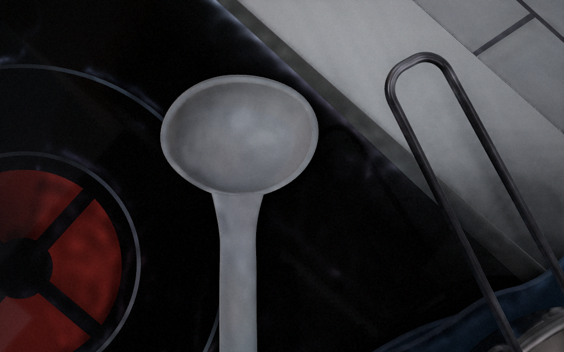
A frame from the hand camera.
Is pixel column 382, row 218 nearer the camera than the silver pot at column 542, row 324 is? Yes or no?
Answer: No.
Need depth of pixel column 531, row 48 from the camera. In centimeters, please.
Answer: ~17.1 centimeters.
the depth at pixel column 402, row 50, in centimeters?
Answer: ~19.1 centimeters.
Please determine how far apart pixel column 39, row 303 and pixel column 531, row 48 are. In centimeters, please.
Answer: ~14.4 centimeters.
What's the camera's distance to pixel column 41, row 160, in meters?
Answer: ~0.171 meters.
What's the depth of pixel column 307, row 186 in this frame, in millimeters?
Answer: ~179 millimeters.
